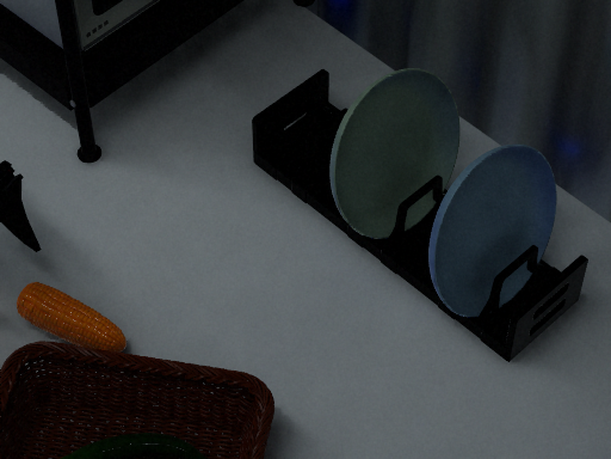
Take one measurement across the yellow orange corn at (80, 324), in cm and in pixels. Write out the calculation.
Physical size ~ 13.4 cm
Edge pixels: (19, 294), (125, 347)
Size in pixels = sqrt((125 - 19)**2 + (347 - 294)**2) = 119 px
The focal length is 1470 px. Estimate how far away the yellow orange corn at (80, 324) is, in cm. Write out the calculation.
Distance from the camera = focal length * physical size / size in pixels = 1470 * 13.4 / 119 = 165.5 cm
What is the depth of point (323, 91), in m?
1.80
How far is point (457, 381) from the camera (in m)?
1.60
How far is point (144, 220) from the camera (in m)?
1.74
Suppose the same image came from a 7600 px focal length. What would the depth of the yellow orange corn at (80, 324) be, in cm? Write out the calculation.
Distance from the camera = focal length * physical size / size in pixels = 7600 * 13.4 / 119 = 855.8 cm
